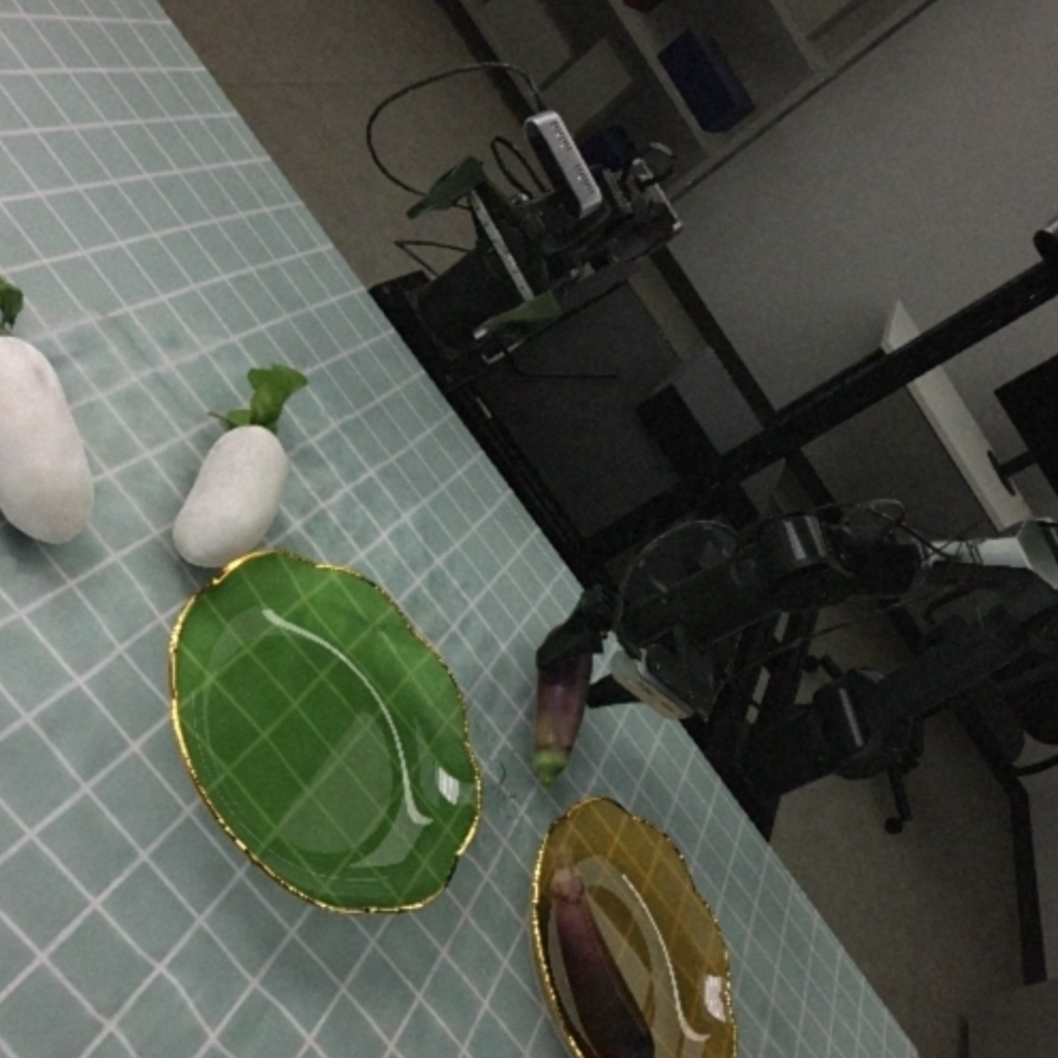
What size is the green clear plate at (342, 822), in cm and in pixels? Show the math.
Physical size ≈ 24.5 cm
Edges: (202, 588), (447, 883)
Size in the image = √((447 - 202)² + (883 - 588)²) = 383 px
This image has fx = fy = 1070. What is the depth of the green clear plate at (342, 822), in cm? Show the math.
Distance = focal length · physical size / size in the image = 1070 · 24.5 / 383 = 68.4 cm
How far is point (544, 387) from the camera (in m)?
1.338
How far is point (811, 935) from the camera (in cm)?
113.4
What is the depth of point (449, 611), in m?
0.895
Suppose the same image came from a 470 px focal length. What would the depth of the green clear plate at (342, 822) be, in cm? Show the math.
Distance = focal length · physical size / size in the image = 470 · 24.5 / 383 = 30.1 cm
